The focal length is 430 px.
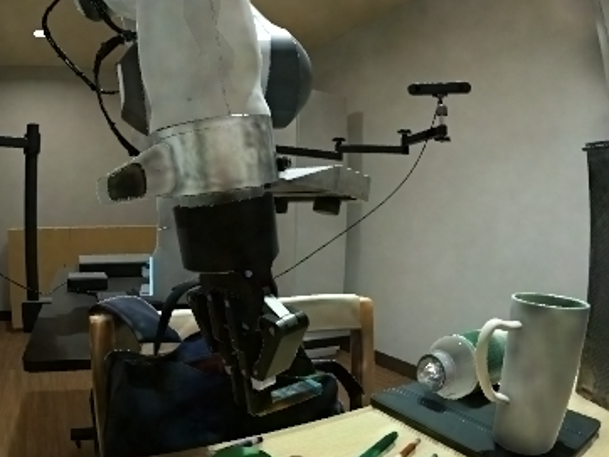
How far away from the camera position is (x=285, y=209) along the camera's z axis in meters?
0.376

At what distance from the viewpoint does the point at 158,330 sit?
1.551 ft

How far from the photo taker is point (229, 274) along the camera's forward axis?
11.80 inches

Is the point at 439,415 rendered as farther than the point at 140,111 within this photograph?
Yes

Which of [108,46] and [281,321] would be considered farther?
[108,46]

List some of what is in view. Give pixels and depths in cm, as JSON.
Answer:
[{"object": "dark tablet case", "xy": [438, 419], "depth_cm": 43.8}, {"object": "white mug", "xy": [556, 340], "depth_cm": 33.8}]

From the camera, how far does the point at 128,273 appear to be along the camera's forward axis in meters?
1.370

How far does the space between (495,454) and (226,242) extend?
1.093ft

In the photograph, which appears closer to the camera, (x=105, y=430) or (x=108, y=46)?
(x=108, y=46)

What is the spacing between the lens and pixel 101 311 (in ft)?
1.734

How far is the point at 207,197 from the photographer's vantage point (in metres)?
0.275

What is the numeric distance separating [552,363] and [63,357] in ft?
2.098

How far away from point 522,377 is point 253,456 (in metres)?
0.263

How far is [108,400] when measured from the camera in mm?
408

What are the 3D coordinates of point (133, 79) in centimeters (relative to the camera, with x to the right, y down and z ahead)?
(-12.6, -11.7, 29.4)

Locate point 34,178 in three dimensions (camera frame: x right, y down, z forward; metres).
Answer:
(-0.648, -0.137, 0.885)

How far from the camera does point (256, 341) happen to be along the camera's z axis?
0.309 metres

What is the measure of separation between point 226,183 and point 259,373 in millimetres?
136
